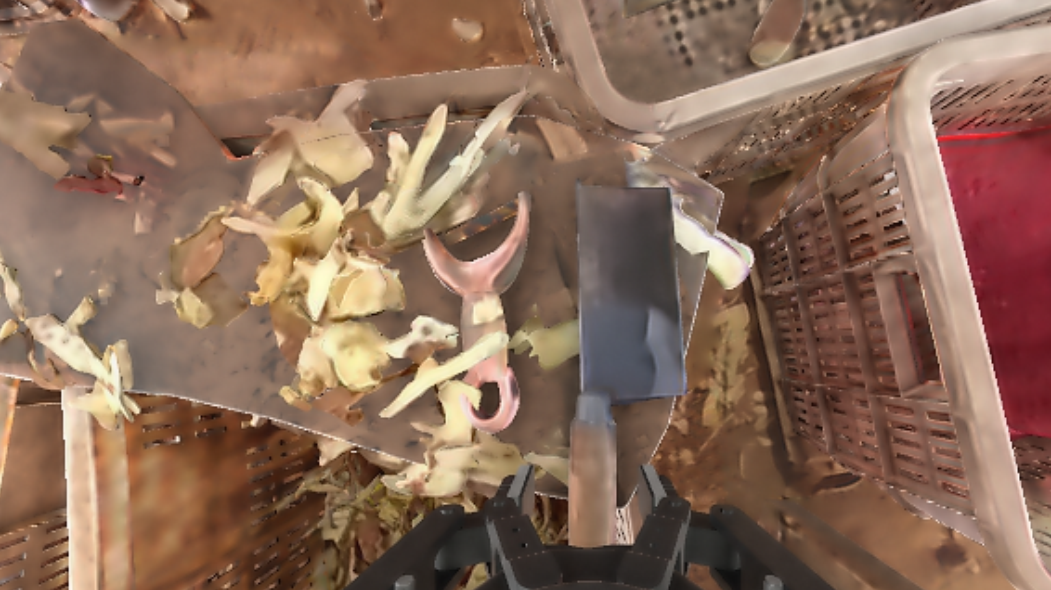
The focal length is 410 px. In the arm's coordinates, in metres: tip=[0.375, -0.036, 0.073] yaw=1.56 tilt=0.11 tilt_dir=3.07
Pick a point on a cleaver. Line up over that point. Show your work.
Cleaver: at (617, 320)
Where the gripper would land: (585, 472)
Error right in the image ≈ 0.018 m
Error up in the image ≈ 0.084 m
Image right, in the arm's axes = (cos(yaw), sin(yaw)) = (cos(1.56), sin(1.56)) = (0.011, 1.000)
Image up, in the arm's axes = (-sin(yaw), cos(yaw)) = (-1.000, 0.011)
Move = error right × image right + error up × image up = 0.018 × (0.011, 1.000) + 0.084 × (-1.000, 0.011) = (-0.084, 0.019) m
Goal = tip + move = (0.375, -0.036) + (-0.084, 0.019) = (0.291, -0.017) m
Distance to move = √((-0.084)² + 0.019²) = 0.086 m
Lined up already (within 0.02 m)? 0.086 ≥ 0.02, so no
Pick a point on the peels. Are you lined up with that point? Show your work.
Peels: at (318, 282)
Where the gripper would land: (585, 472)
Error right in the image ≈ -0.150 m
Error up in the image ≈ 0.103 m
Image right, in the arm's axes = (cos(yaw), sin(yaw)) = (cos(1.56), sin(1.56)) = (0.011, 1.000)
Image up, in the arm's axes = (-sin(yaw), cos(yaw)) = (-1.000, 0.011)
Move = error right × image right + error up × image up = -0.150 × (0.011, 1.000) + 0.103 × (-1.000, 0.011) = (-0.105, -0.149) m
Goal = tip + move = (0.375, -0.036) + (-0.105, -0.149) = (0.270, -0.185) m
Distance to move = √((-0.105)² + (-0.149)²) = 0.182 m
Lined up (within 0.02 m)? 0.182 ≥ 0.02, so no
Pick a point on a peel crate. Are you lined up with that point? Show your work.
Peel crate: at (127, 572)
Where the gripper would land: (585, 472)
Error right in the image ≈ -0.298 m
Error up in the image ≈ -0.080 m
Image right, in the arm's axes = (cos(yaw), sin(yaw)) = (cos(1.56), sin(1.56)) = (0.011, 1.000)
Image up, in the arm's axes = (-sin(yaw), cos(yaw)) = (-1.000, 0.011)
Move = error right × image right + error up × image up = -0.298 × (0.011, 1.000) + (-0.080) × (-1.000, 0.011) = (0.077, -0.299) m
Goal = tip + move = (0.375, -0.036) + (0.077, -0.299) = (0.452, -0.335) m
Distance to move = √(0.077² + (-0.299)²) = 0.309 m
Lined up (within 0.02 m)? 0.309 ≥ 0.02, so no
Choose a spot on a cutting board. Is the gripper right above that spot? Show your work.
Cutting board: at (56, 255)
Where the gripper would land: (585, 472)
Error right in the image ≈ -0.318 m
Error up in the image ≈ 0.122 m
Image right, in the arm's axes = (cos(yaw), sin(yaw)) = (cos(1.56), sin(1.56)) = (0.011, 1.000)
Image up, in the arm's axes = (-sin(yaw), cos(yaw)) = (-1.000, 0.011)
Move = error right × image right + error up × image up = -0.318 × (0.011, 1.000) + 0.122 × (-1.000, 0.011) = (-0.125, -0.317) m
Goal = tip + move = (0.375, -0.036) + (-0.125, -0.317) = (0.250, -0.353) m
Distance to move = √((-0.125)² + (-0.317)²) = 0.341 m
Lined up (within 0.02 m)? 0.341 ≥ 0.02, so no
